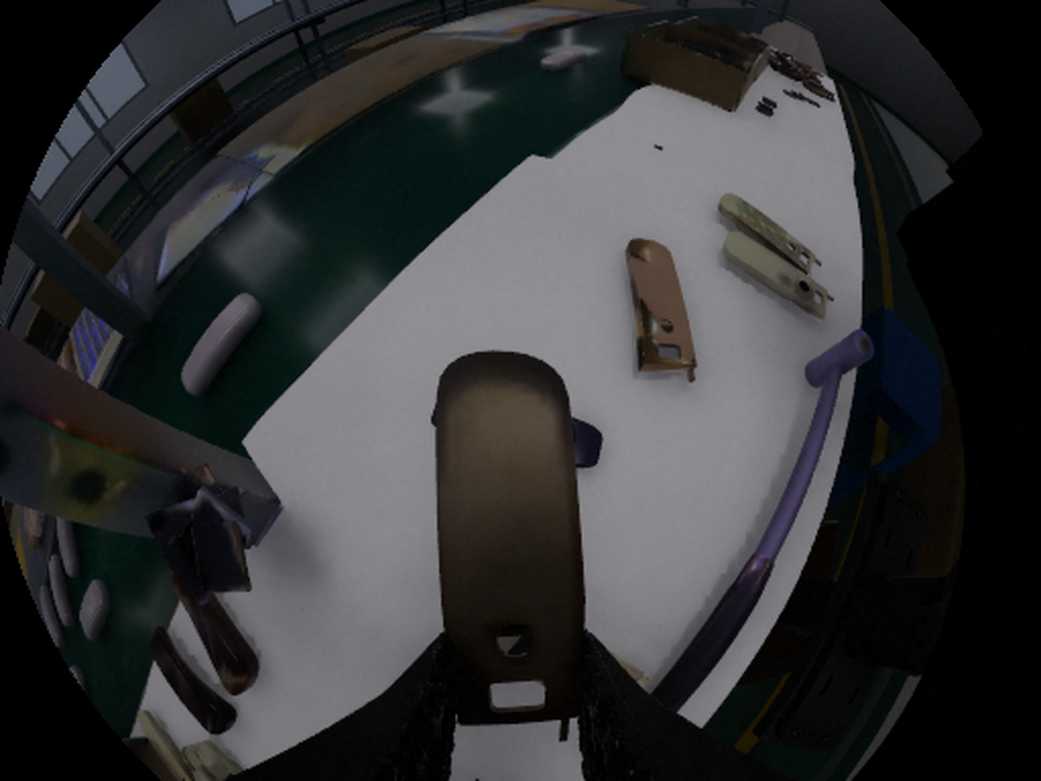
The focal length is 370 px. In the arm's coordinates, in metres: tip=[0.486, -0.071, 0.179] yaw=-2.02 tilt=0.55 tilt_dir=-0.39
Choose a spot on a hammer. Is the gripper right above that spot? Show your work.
Hammer: at (671, 686)
Spot straight below the gripper: (525, 590)
Offset right in the picture ≈ 0.074 m
Offset up in the picture ≈ -0.057 m
Picture right, in the arm's axes = (cos(yaw), sin(yaw)) = (cos(-2.02), sin(-2.02)) = (-0.434, -0.901)
Picture up, in the arm's axes = (-sin(yaw), cos(yaw)) = (0.901, -0.434)
Move = offset right × picture right + offset up × picture up = 0.074 × (-0.434, -0.901) + (-0.057) × (0.901, -0.434) = (-0.083, -0.042) m
Target = tip + move = (0.486, -0.071) + (-0.083, -0.042) = (0.403, -0.113) m
Length of the move = √((-0.083)² + (-0.042)²) = 0.093 m
Lined up (within 0.02 m)? 0.093 ≥ 0.02, so no
